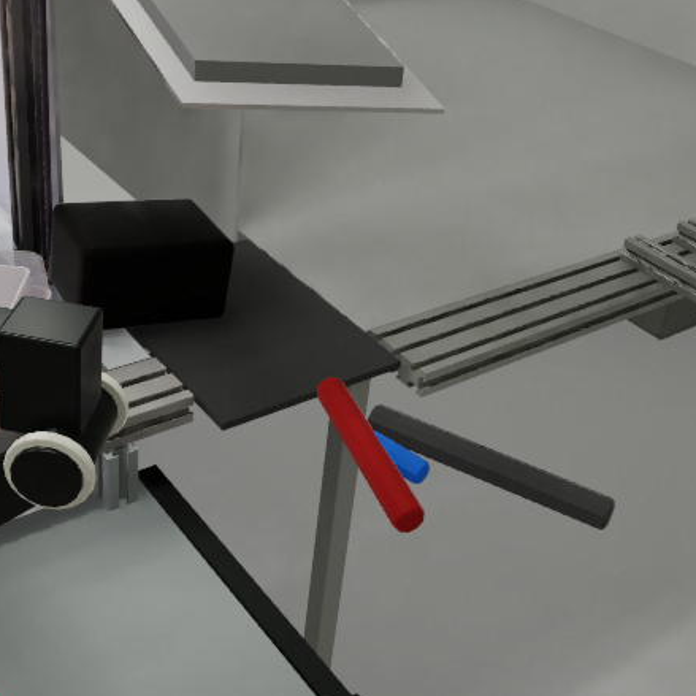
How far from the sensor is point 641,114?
1.746 m

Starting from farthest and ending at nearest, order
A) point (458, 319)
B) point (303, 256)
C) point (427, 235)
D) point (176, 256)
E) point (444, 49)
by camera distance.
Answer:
point (444, 49), point (427, 235), point (303, 256), point (458, 319), point (176, 256)

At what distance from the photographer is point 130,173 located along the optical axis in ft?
4.682

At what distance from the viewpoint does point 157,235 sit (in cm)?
100.9

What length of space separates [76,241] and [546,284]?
54.4cm

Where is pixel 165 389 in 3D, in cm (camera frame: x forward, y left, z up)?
(94.5, 16.3, -3.7)

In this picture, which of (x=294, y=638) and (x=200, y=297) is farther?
(x=200, y=297)

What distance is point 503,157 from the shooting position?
152.0cm

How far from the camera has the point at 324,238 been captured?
1246 mm

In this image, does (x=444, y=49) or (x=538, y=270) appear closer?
(x=538, y=270)

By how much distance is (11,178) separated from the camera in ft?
3.403

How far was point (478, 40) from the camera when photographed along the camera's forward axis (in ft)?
6.608

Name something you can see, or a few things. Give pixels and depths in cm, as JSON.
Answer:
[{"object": "black case", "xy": [103, 251], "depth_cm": 96.3}]

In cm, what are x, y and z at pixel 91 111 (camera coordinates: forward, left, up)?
(148.0, 36.4, 33.5)

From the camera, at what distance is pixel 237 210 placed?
1224 mm

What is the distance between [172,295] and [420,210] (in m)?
0.435

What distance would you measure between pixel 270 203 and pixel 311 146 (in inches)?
8.02

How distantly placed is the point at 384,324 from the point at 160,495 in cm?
29.6
